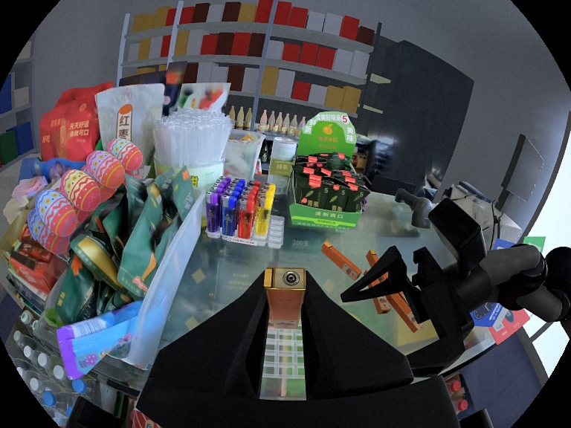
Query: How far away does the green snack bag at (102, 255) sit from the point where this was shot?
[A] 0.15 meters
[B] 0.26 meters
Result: A
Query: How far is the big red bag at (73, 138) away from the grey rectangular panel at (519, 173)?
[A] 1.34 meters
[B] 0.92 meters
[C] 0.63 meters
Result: A
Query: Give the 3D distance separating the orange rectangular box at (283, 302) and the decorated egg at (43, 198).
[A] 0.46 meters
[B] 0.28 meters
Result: B
